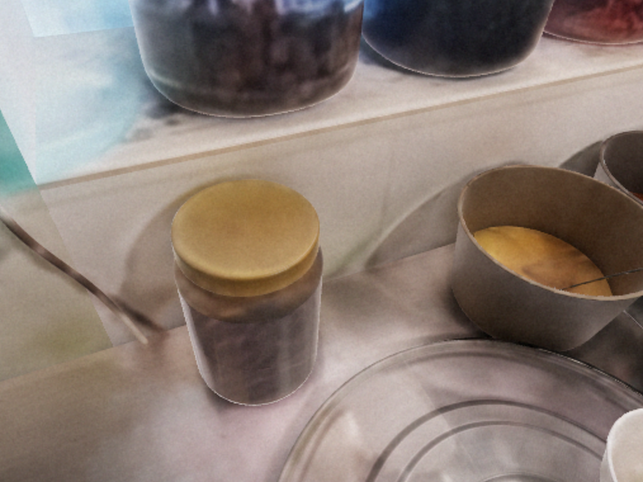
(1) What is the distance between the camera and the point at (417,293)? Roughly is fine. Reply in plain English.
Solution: 54 cm from the camera.
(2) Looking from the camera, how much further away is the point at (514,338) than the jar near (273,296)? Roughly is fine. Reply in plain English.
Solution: The point at (514,338) is farther by 14 cm.
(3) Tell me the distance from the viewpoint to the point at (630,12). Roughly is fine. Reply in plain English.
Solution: Its depth is about 51 cm.
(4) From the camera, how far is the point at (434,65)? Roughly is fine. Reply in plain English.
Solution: The depth is 45 cm.
